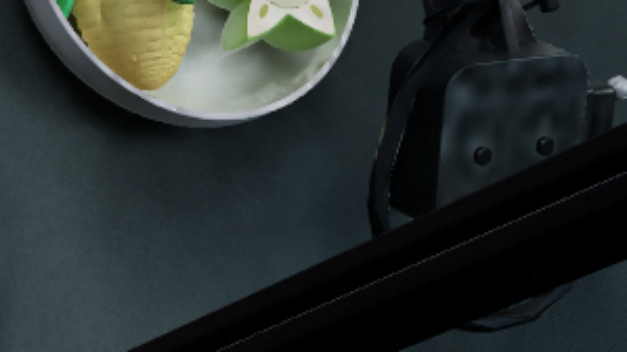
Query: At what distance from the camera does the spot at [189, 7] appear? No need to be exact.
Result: approx. 106 cm
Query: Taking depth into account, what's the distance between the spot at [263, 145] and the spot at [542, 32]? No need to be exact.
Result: approx. 12 cm
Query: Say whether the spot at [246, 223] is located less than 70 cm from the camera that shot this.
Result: no
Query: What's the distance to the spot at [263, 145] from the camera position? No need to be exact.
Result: approx. 111 cm
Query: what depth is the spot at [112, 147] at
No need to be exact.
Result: approx. 108 cm
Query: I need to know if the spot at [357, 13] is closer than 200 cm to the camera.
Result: yes
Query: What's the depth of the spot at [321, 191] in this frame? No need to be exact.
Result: approx. 111 cm
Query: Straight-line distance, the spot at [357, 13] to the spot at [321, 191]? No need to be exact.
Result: approx. 6 cm
